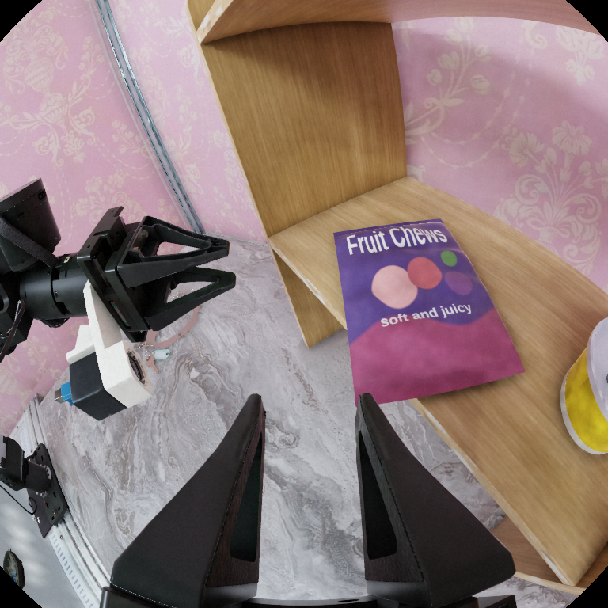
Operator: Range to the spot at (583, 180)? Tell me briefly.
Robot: 18.0 centimetres or so.
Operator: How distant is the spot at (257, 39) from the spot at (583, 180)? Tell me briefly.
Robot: approx 37.2 centimetres
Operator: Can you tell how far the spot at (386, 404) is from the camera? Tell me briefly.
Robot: The camera is 34.3 centimetres from the spot at (386, 404).
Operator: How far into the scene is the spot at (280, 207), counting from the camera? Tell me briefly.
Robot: Roughly 26.4 centimetres from the viewpoint.
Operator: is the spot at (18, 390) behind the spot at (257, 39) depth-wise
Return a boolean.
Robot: True
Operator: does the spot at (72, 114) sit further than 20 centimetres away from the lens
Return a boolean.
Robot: True
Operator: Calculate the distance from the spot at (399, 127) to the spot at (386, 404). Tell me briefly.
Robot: About 34.9 centimetres.
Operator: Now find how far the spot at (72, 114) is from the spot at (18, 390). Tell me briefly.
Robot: Roughly 73.9 centimetres.
